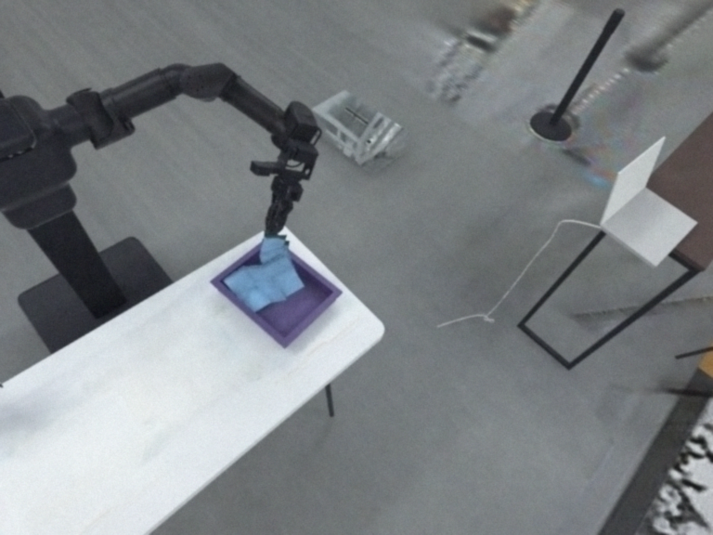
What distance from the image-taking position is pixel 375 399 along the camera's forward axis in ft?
7.08

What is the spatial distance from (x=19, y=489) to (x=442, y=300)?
1.95m

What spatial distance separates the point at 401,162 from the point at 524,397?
5.584 feet

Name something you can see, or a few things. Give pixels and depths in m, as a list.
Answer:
- blue garment [266,289]: 1.494 m

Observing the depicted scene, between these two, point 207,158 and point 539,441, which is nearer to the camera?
point 539,441

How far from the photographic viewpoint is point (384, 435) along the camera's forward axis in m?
2.07

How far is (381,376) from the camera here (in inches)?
87.67

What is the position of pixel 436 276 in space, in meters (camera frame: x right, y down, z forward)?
(0.462, 0.051, 2.604)

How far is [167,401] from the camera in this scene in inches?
51.85

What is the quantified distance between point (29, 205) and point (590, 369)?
8.234 ft

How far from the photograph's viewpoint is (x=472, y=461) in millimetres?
2050

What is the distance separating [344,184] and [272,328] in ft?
5.54

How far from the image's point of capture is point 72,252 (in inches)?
64.54

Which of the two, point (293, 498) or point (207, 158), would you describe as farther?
point (207, 158)

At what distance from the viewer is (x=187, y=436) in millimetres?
1271

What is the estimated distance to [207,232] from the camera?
102.20 inches

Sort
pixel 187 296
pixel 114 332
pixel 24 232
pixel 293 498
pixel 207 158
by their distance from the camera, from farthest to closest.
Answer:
pixel 207 158 > pixel 24 232 > pixel 293 498 > pixel 187 296 > pixel 114 332

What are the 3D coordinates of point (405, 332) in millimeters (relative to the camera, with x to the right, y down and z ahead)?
(256, 339, 2380)
